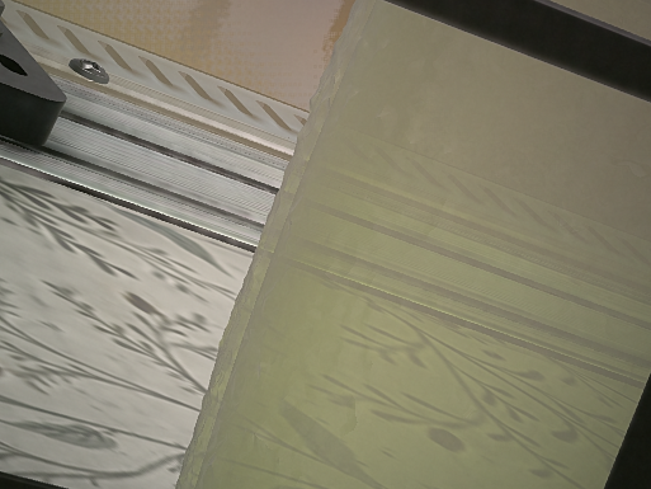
Input: For this image, determine the depth of the point at (170, 422). Answer in inches.
Output: about 21.4 inches
Input: How far is the point at (152, 252) from where the picture was taken? Answer in inches.
Output: about 25.1 inches
Input: What's the camera's distance to the point at (10, 80)? Answer in inches.
Output: about 26.1 inches
Input: distance from camera to the point at (127, 299)? Answer in inches.
Output: about 23.6 inches
Input: How far away from the viewer does the point at (246, 206) sit? Answer in inches.
Output: about 27.8 inches
Input: Work out how far the point at (182, 290) is from the camera's viewpoint. Answer in inches.
Output: about 24.5 inches
Input: What's the depth to the point at (161, 272)? Answer in inches.
Output: about 24.7 inches
